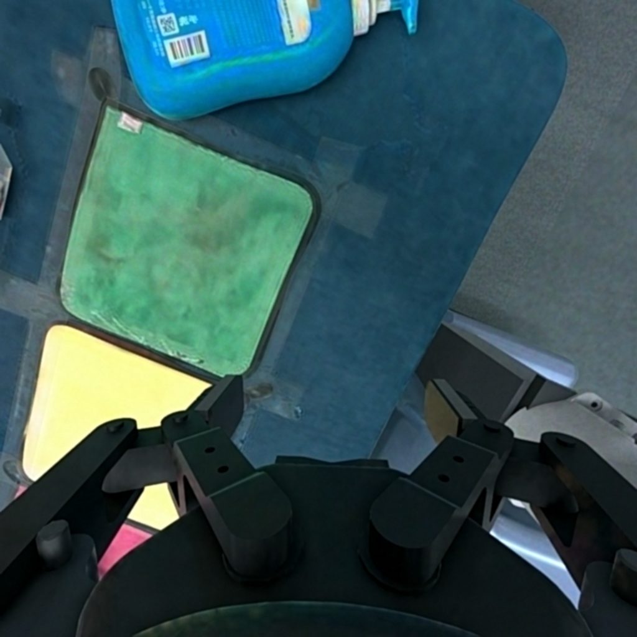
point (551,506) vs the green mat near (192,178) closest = point (551,506)
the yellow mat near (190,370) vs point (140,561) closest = point (140,561)
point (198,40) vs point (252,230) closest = point (198,40)
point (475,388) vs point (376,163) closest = point (376,163)
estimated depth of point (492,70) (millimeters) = 346
